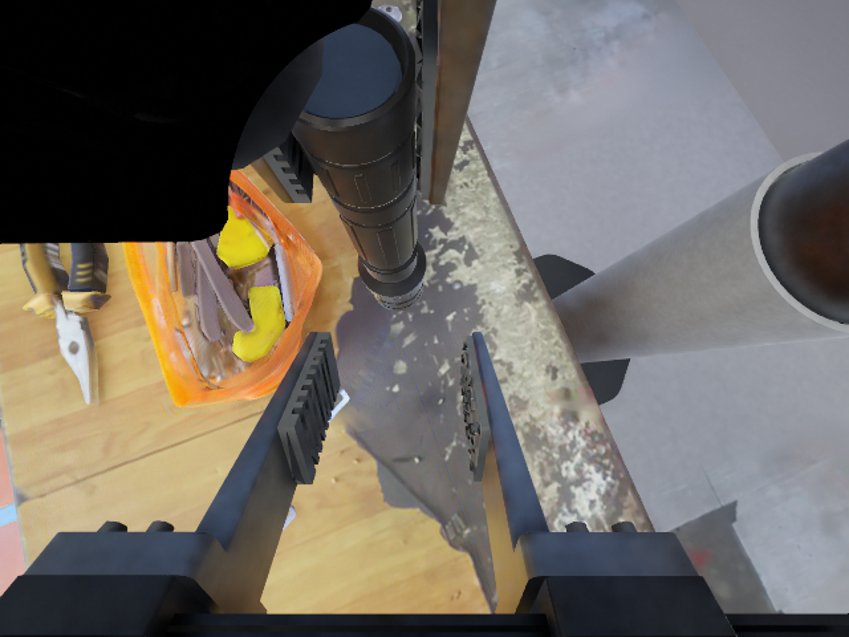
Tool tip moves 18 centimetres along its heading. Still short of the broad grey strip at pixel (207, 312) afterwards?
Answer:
nope
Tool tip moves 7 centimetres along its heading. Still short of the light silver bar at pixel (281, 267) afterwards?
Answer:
yep
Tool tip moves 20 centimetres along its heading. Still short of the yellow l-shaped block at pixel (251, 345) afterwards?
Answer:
nope
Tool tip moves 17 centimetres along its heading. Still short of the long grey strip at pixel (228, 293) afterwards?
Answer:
nope
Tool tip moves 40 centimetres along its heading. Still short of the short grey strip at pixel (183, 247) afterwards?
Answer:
nope
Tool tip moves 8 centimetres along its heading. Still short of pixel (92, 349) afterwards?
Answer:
yep
